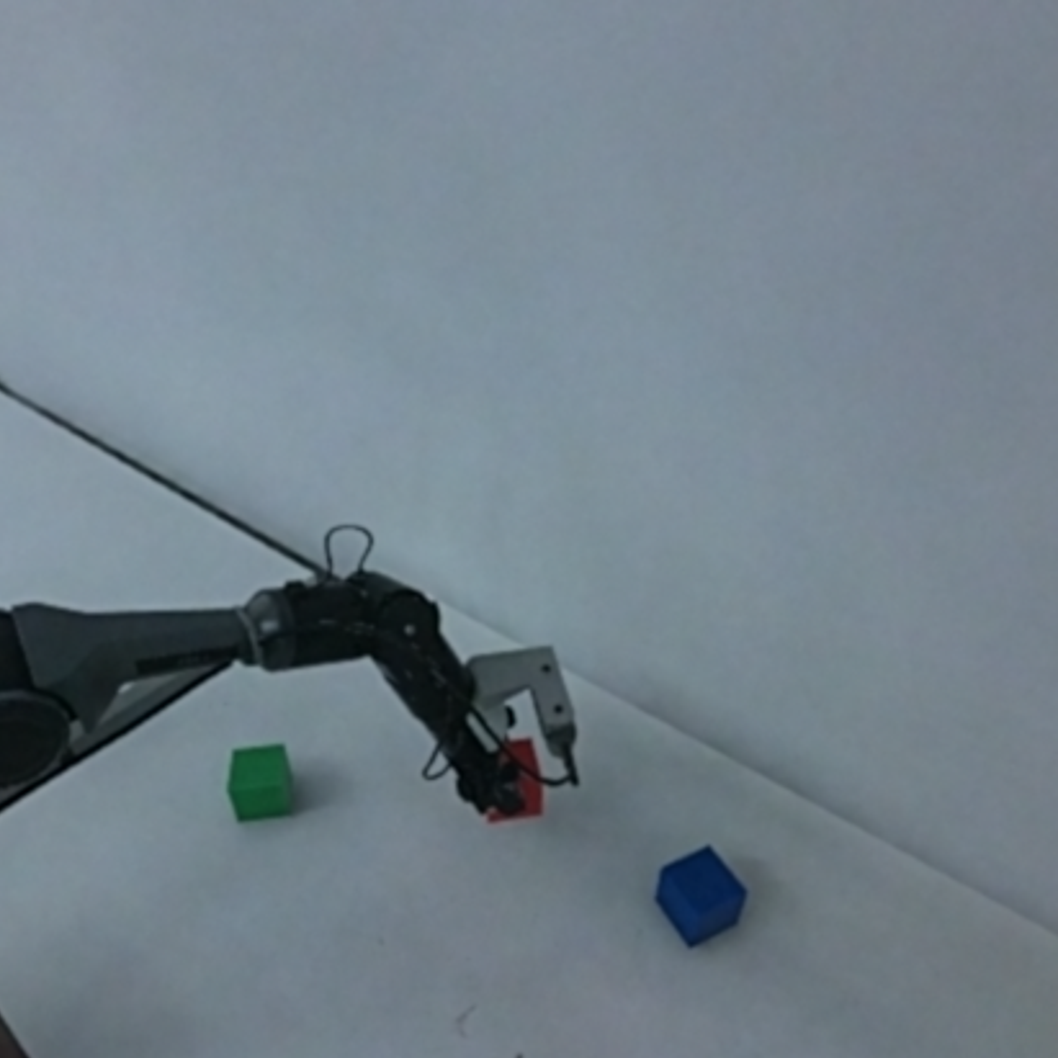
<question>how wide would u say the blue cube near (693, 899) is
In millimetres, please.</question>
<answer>69</answer>
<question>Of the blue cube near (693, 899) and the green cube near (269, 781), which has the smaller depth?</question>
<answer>blue cube</answer>
